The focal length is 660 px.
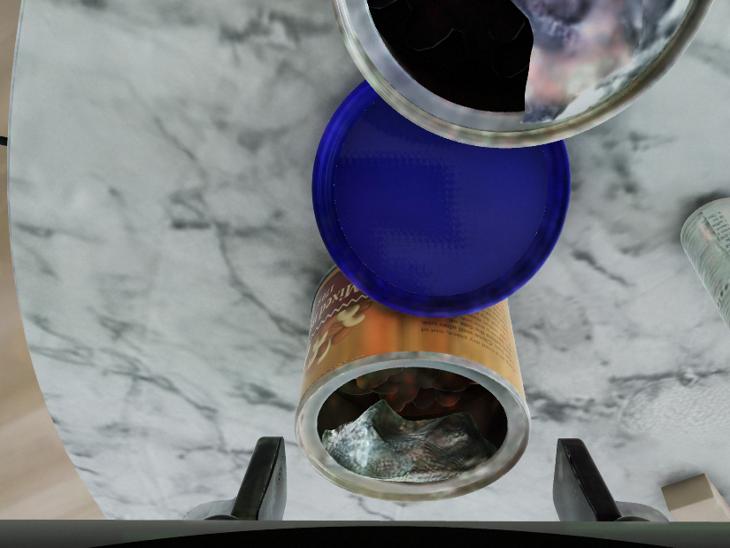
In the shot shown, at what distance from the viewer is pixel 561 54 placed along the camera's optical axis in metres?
0.156

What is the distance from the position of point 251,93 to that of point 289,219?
5.2 centimetres

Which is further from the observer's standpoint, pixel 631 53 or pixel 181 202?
pixel 181 202

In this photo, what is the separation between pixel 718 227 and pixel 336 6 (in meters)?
0.164

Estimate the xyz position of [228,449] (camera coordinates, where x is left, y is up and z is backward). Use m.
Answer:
(0.073, -0.094, -0.354)

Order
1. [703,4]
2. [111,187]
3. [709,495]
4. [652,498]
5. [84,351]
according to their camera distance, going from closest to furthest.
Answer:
[703,4] < [111,187] < [84,351] < [709,495] < [652,498]

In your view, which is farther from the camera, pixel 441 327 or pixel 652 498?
pixel 652 498

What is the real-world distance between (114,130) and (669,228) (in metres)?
0.210

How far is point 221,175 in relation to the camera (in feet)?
0.805

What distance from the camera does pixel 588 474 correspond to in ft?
0.542

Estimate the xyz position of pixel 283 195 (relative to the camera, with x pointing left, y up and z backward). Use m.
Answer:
(0.031, 0.030, -0.250)

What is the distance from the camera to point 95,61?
0.720ft

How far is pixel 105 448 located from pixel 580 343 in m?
0.252

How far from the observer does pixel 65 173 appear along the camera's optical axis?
248mm

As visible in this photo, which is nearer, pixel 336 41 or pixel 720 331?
pixel 336 41

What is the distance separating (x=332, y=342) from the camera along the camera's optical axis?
0.232 meters

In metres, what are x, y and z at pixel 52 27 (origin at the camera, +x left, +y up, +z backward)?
(0.099, 0.078, -0.213)

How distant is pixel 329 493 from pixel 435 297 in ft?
0.655

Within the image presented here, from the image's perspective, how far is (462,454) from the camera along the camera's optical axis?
0.856 ft

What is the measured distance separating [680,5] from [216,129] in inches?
5.99

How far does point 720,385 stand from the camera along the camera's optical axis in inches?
12.13

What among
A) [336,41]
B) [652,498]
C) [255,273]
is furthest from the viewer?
[652,498]

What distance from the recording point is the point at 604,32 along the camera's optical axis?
151 millimetres
